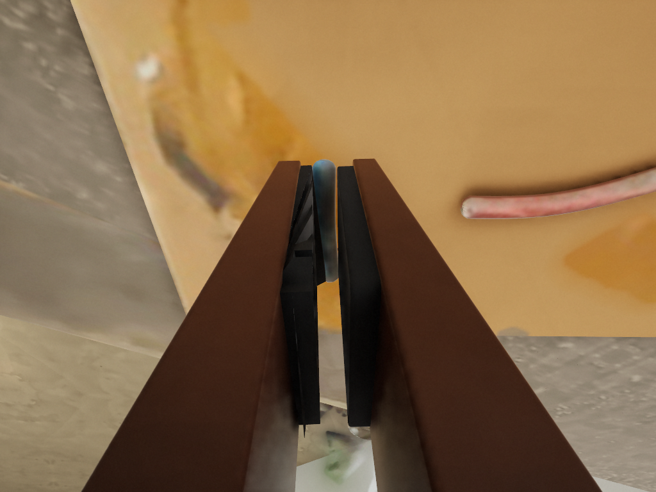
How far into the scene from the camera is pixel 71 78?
0.105 metres

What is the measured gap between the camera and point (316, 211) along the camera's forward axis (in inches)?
2.52

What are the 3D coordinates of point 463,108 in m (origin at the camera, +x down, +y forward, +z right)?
(-0.045, 0.108, 0.044)

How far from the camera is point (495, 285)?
150 millimetres

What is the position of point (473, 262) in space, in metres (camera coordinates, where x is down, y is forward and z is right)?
(0.007, 0.143, 0.063)

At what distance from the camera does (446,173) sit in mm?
120

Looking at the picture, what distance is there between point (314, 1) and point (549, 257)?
0.134 m

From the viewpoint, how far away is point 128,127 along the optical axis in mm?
109

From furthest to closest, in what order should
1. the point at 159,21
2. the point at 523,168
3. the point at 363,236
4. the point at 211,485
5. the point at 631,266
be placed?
the point at 631,266
the point at 523,168
the point at 159,21
the point at 363,236
the point at 211,485

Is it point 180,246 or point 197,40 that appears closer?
point 197,40

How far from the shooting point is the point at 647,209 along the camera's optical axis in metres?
0.130

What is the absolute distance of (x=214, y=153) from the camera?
115 millimetres

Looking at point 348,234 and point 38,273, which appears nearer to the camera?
point 348,234

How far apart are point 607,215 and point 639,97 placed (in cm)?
4.5

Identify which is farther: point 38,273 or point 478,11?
point 38,273

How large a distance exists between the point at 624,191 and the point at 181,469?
15.3 cm

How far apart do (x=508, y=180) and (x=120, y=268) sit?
0.542ft

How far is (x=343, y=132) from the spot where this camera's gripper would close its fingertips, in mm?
55

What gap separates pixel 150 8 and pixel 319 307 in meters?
0.124

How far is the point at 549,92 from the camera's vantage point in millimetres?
106

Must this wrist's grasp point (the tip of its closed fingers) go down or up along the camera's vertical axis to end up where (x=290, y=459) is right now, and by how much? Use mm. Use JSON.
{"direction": "down", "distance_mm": 28}

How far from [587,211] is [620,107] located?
39mm

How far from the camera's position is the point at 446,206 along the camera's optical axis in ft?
0.419

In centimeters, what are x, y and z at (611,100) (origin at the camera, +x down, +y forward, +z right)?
(-4.8, 10.7, 9.2)

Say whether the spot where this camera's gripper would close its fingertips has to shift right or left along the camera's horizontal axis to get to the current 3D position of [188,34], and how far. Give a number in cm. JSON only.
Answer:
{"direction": "left", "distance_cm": 4.1}

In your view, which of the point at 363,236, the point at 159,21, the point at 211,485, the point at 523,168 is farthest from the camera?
the point at 523,168

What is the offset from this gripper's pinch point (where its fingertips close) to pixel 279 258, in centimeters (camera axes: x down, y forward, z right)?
(0.6, -3.4, -0.5)
